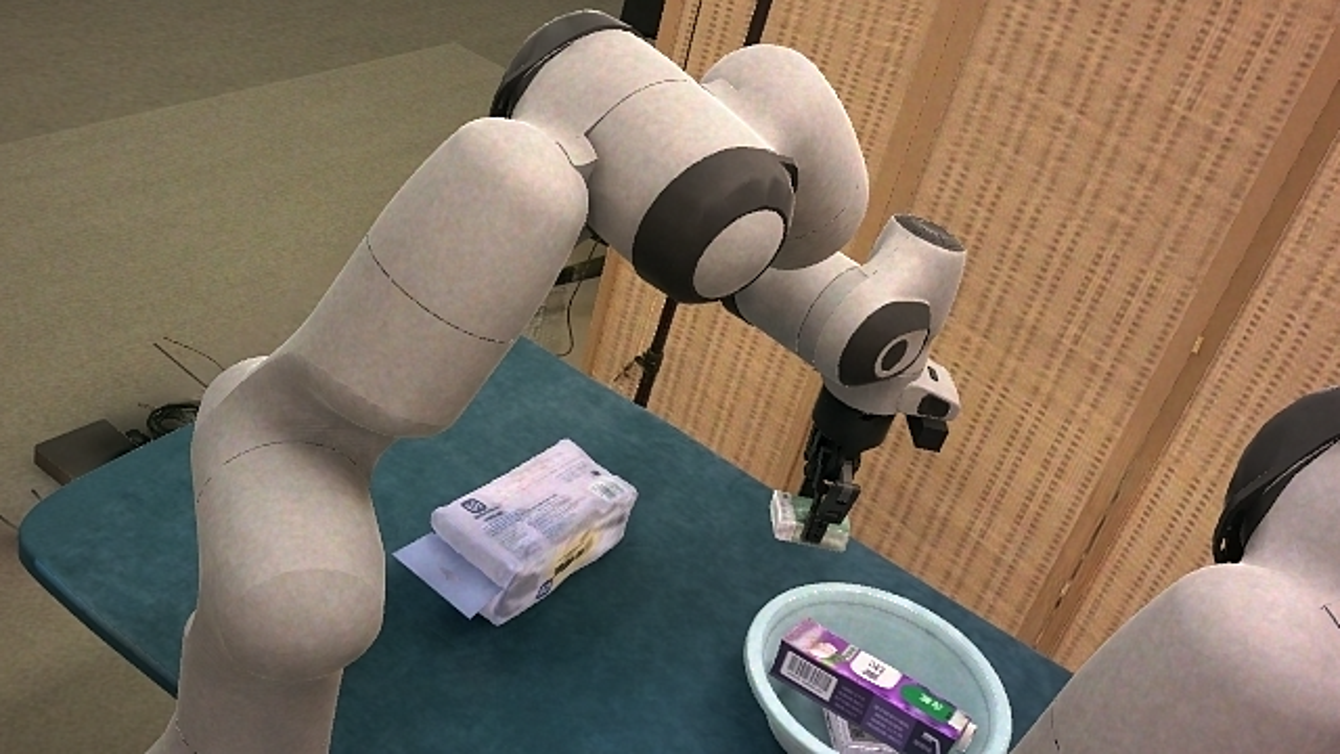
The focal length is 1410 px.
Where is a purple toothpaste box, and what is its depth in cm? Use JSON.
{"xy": [939, 732], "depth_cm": 126.7}
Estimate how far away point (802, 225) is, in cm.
96.2
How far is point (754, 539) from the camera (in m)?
1.598
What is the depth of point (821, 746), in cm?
124.3
